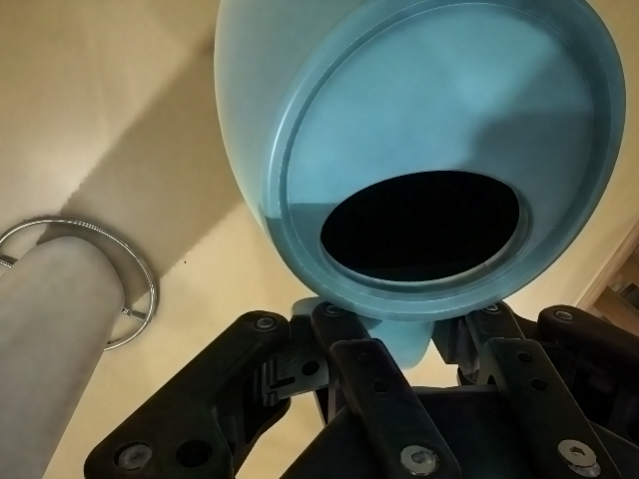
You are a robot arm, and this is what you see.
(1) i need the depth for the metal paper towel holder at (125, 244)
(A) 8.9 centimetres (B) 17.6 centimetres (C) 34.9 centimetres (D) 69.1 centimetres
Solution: C
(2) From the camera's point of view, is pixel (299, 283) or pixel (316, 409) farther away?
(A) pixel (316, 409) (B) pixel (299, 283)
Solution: A
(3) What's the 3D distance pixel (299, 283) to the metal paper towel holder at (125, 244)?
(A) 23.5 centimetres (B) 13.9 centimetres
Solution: B
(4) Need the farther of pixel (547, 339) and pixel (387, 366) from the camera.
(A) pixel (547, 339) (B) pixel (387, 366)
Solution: A
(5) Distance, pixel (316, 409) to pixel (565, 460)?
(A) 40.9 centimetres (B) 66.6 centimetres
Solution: A
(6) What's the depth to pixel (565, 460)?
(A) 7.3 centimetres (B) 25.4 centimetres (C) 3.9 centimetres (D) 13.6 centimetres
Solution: A
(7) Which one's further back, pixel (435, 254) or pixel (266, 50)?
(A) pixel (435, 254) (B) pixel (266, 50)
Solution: A
